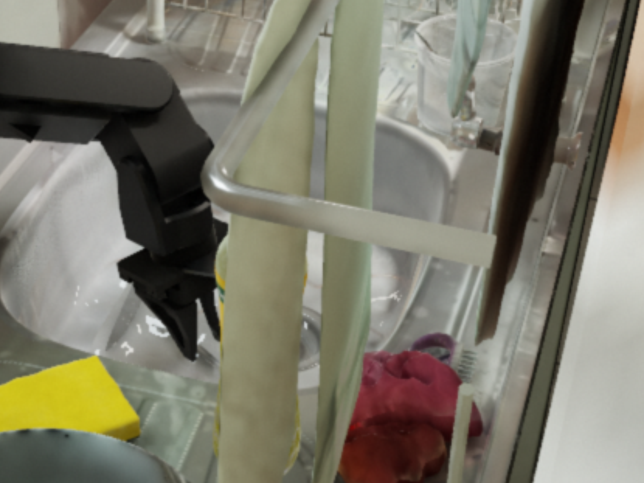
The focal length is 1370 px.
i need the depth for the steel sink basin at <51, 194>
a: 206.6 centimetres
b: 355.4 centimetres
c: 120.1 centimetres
c
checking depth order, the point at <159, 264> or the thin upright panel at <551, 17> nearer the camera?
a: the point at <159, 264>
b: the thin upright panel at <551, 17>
b
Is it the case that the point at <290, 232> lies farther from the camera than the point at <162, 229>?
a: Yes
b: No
b
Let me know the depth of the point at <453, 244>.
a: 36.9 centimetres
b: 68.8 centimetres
a
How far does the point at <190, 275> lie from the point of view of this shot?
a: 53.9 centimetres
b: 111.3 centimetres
b
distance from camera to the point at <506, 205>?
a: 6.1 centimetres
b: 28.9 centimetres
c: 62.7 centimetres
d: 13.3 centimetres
c
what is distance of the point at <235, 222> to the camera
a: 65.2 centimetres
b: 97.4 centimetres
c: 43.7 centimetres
c
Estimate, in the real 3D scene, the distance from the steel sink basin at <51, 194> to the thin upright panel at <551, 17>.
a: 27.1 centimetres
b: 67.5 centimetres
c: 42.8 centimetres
b
